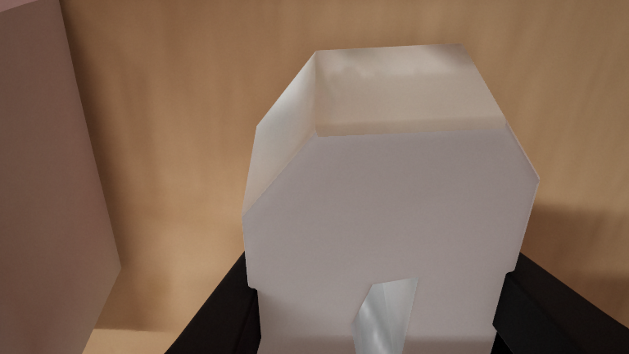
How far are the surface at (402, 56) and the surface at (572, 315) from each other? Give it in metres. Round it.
about 0.04 metres
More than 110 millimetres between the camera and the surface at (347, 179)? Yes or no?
no
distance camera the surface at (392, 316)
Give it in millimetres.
about 91 millimetres
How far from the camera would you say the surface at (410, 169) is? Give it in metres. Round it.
about 0.06 metres
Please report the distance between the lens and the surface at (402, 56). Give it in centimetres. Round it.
about 8 centimetres
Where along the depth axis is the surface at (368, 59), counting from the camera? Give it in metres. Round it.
about 0.08 metres
